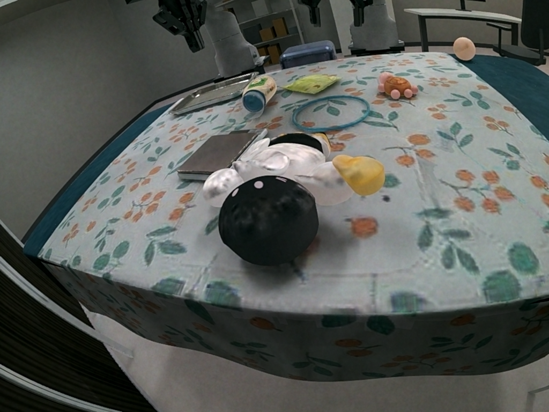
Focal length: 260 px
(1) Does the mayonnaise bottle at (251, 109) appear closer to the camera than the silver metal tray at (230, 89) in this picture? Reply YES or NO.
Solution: YES
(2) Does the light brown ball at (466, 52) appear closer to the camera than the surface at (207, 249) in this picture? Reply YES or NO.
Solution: NO
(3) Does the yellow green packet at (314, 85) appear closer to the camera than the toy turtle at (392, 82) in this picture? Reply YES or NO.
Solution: NO
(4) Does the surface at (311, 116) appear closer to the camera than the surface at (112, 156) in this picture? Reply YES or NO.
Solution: YES
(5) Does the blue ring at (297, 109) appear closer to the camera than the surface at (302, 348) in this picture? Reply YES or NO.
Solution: NO
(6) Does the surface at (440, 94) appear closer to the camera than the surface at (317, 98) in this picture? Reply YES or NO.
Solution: YES
